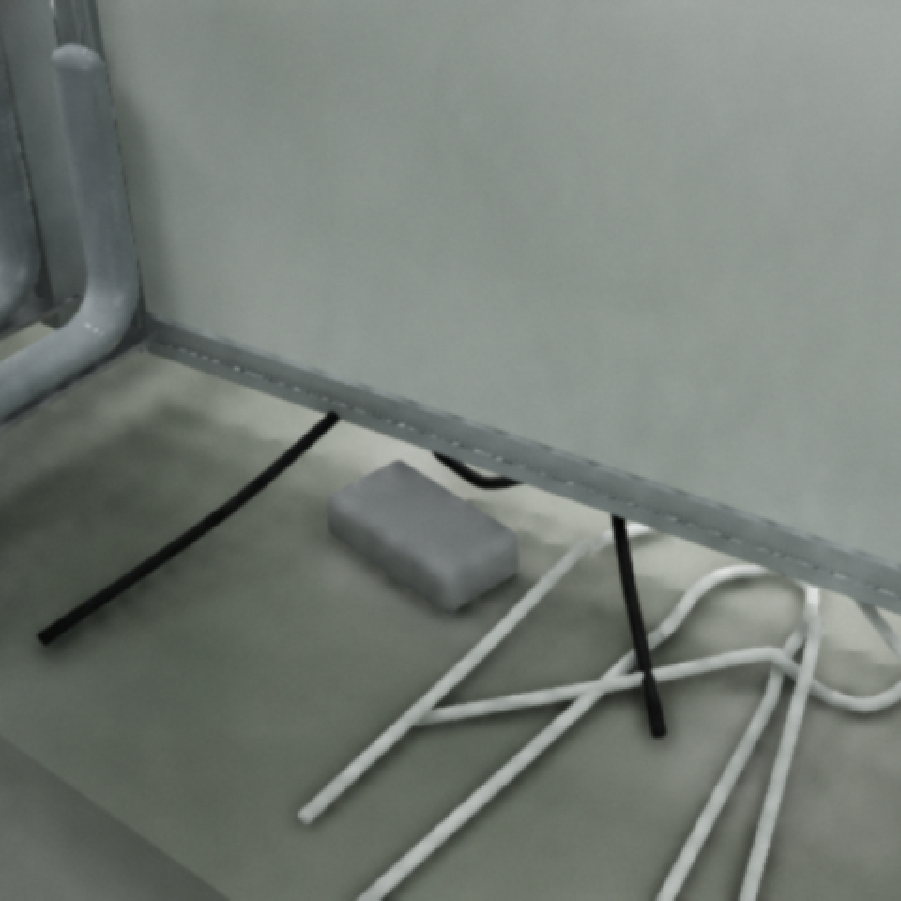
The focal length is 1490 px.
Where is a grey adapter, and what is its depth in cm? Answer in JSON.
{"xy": [381, 509], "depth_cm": 86.3}
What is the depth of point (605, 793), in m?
0.724
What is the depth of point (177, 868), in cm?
68.2
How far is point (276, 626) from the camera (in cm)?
82.3
